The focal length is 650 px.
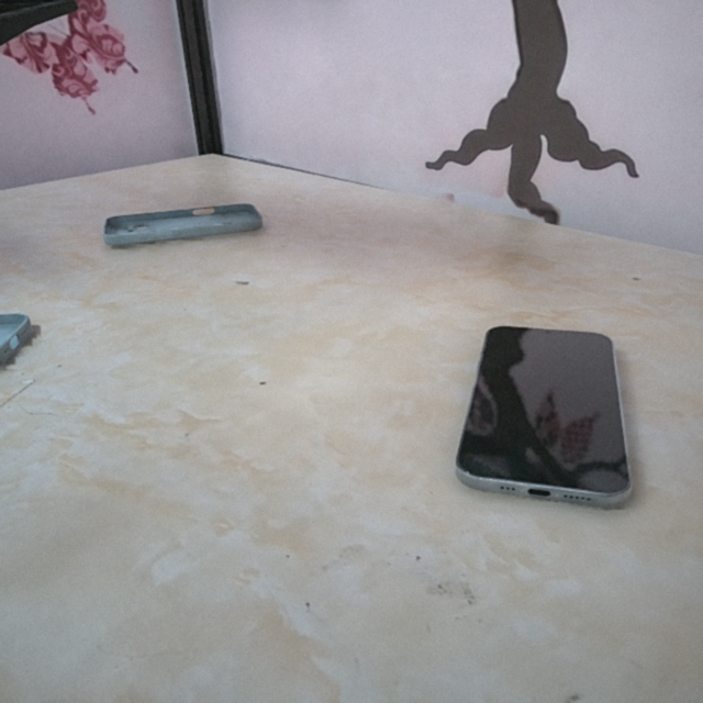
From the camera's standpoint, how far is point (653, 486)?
273 mm

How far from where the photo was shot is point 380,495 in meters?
0.274

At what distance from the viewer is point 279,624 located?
0.714ft

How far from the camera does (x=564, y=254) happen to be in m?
0.538

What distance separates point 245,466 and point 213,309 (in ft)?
0.633

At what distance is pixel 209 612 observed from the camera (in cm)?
22.3

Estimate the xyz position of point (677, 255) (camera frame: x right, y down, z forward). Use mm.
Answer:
(262, -77, 524)

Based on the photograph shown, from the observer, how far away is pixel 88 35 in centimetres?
93.0

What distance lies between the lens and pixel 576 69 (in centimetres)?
61.6

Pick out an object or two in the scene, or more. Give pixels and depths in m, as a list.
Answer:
- grey-blue phone case [168, 227]: 0.647 m
- black phone [556, 391]: 0.325 m

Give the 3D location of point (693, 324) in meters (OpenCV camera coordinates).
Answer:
(0.215, -0.017, 0.409)

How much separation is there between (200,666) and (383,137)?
2.364 ft

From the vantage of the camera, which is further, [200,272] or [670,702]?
[200,272]

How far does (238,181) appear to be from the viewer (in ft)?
2.754

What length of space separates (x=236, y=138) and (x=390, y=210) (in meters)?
0.479

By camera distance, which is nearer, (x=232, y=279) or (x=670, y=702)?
(x=670, y=702)

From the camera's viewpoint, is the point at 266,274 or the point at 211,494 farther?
the point at 266,274

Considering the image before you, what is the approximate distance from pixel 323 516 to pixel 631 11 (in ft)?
1.759
